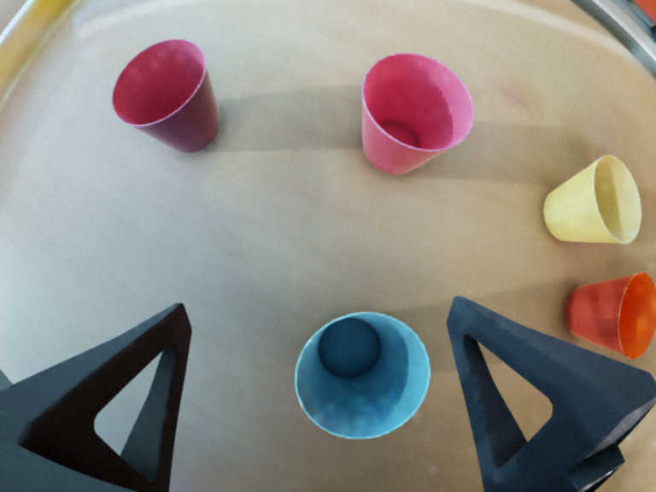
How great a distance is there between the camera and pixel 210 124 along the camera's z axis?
0.748ft

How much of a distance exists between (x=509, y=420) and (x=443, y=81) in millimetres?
210

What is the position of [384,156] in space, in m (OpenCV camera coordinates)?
(0.040, -0.063, 0.215)

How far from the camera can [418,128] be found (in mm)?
253

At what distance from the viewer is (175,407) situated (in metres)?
0.089

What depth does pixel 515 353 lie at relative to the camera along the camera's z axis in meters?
0.070

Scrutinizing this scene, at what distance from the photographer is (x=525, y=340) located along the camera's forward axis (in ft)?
0.220

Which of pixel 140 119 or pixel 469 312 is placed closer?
pixel 469 312

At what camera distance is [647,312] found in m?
0.185

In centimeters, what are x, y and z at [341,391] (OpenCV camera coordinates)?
(1.0, 10.6, 21.4)

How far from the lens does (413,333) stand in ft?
0.540

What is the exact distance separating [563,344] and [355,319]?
19.0 centimetres

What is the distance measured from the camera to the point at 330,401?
0.192 metres

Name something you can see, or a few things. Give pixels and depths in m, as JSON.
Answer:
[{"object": "yellow plastic cup", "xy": [609, 192], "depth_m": 0.214}, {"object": "blue plastic cup", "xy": [354, 385], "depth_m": 0.225}, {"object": "pink plastic cup", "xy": [414, 117], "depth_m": 0.247}, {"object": "purple plastic cup", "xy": [188, 114], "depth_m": 0.187}, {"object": "orange-red plastic cup", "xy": [617, 314], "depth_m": 0.173}]

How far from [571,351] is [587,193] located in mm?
208

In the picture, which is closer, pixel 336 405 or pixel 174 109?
pixel 336 405

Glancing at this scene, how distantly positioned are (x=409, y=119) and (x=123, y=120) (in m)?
0.227

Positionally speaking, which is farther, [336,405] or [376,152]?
[376,152]
